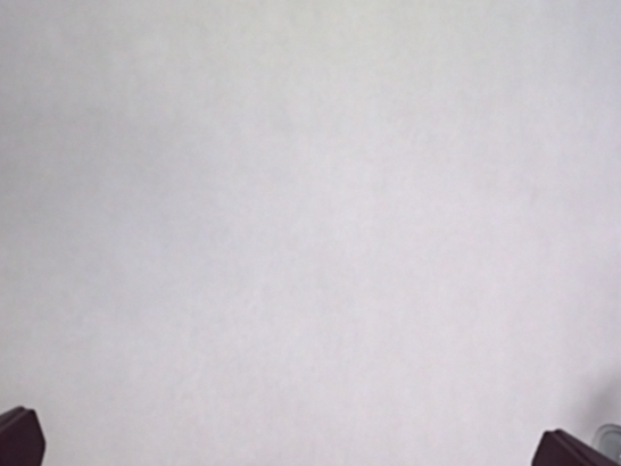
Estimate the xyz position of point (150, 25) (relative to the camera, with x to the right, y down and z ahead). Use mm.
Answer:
(-38, -49, 204)

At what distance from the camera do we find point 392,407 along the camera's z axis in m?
0.316

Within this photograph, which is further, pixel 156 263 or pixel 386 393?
pixel 386 393

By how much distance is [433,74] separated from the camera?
31.2 centimetres

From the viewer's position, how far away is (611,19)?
1.480 ft

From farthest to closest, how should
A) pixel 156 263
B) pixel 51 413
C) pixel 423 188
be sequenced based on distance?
pixel 423 188, pixel 156 263, pixel 51 413

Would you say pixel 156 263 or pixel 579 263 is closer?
pixel 156 263

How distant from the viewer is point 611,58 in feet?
1.503

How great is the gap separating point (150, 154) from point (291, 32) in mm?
63

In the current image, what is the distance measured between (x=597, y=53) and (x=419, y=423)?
0.225 meters

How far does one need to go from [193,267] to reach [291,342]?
5.1 centimetres

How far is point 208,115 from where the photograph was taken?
0.731ft

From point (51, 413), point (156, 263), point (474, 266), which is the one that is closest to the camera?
point (51, 413)

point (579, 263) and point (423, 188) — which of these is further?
point (579, 263)

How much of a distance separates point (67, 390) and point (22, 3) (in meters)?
0.086

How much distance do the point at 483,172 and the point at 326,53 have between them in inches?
4.66

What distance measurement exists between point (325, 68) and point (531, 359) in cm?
21.9

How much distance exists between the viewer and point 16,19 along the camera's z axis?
176mm

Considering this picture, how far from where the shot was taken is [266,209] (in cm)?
24.6

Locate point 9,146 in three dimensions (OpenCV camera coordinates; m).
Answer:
(-0.062, -0.018, 0.178)

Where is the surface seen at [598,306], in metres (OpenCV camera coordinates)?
(0.164, 0.042, 0.488)

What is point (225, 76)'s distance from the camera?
22.6 cm

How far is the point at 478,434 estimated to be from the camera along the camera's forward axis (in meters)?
0.378
